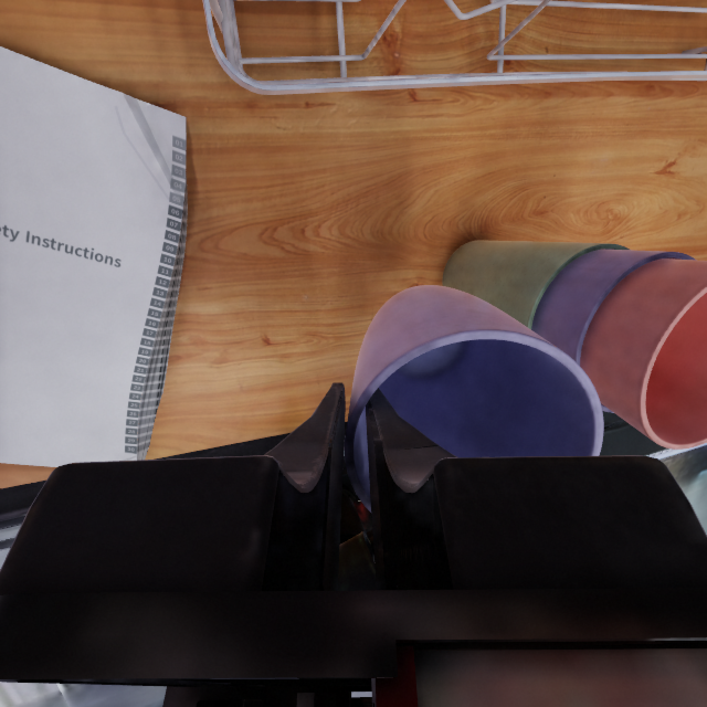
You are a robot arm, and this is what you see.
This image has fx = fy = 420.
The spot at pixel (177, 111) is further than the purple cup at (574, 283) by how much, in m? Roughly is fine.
Roughly 0.04m
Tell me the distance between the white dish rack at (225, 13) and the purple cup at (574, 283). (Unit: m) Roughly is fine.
Roughly 0.21m
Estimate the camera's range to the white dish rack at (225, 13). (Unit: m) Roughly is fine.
Roughly 0.18m
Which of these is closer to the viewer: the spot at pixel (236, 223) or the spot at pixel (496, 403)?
The spot at pixel (496, 403)
